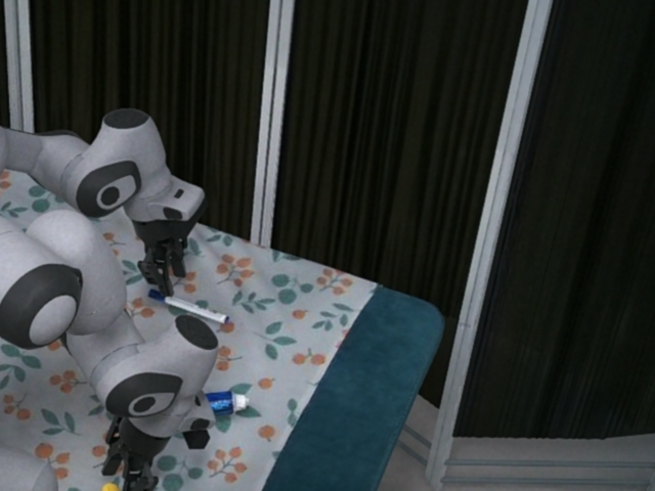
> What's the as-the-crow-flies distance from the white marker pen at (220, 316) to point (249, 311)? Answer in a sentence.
The distance of the white marker pen at (220, 316) from point (249, 311) is about 0.2 feet.
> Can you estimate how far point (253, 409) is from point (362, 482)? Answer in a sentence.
The distance of point (362, 482) from point (253, 409) is about 0.7 feet.
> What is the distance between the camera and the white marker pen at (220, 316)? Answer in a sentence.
The camera is separated from the white marker pen at (220, 316) by 8.6 feet.
